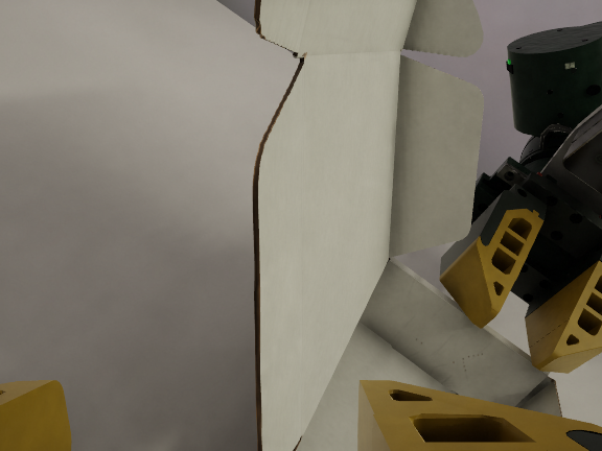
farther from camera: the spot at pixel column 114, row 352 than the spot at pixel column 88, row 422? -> Yes.
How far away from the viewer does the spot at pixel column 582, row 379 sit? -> 15.6 in.
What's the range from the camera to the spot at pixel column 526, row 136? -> 29.6 in.
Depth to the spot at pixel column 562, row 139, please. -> 14.5 in.
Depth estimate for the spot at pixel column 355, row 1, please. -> 5.7 in.
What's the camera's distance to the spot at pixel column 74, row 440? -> 6.4 in.
